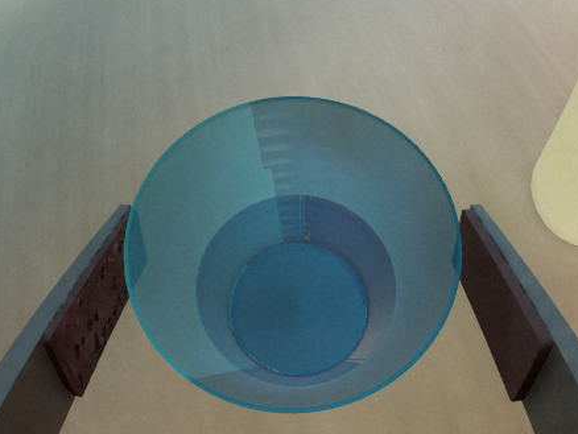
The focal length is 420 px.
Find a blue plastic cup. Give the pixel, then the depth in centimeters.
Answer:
[252,294], 13.2 centimeters

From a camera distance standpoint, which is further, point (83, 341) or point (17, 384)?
point (83, 341)

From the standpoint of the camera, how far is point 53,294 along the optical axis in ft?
0.27

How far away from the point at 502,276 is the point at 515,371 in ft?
0.07

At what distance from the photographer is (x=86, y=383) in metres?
0.08

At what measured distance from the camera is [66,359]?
0.251ft

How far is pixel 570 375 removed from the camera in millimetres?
60

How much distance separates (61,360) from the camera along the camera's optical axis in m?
0.07

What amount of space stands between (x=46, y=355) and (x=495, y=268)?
0.331 feet

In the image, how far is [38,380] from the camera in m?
0.07

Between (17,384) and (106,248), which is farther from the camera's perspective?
(106,248)

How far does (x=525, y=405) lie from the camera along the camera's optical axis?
2.94 inches

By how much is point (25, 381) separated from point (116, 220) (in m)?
0.06

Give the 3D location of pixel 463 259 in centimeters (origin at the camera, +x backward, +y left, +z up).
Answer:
(-11.1, -5.0, -1.3)

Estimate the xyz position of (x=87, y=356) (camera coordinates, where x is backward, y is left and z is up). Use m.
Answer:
(-0.086, 0.047, -0.033)

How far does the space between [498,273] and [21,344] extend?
104mm

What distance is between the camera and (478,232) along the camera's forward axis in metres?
0.10
